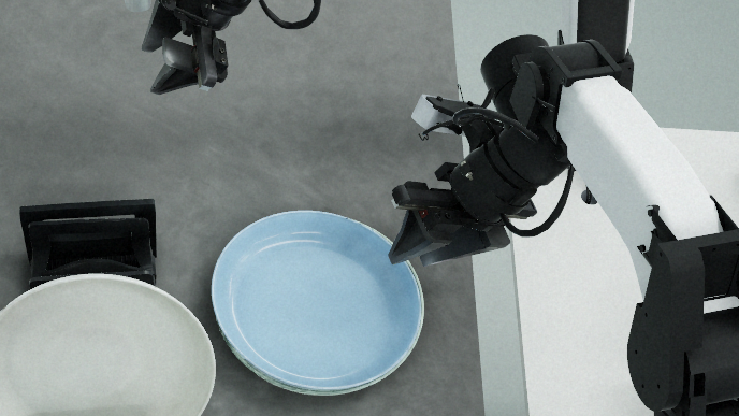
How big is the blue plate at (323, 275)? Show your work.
Actual size ≈ 19.7 cm
Edge pixels: (211, 300), (420, 300)
Apparent size = 420 - 211 = 209 px
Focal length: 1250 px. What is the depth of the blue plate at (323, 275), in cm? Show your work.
Depth = focal length × actual size / apparent size = 1250 × 19.7 / 209 = 117.8 cm
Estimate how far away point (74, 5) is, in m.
1.374
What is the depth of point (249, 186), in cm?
126.3
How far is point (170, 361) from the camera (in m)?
1.053
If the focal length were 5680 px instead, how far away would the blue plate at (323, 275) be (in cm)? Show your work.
Depth = focal length × actual size / apparent size = 5680 × 19.7 / 209 = 535.4 cm
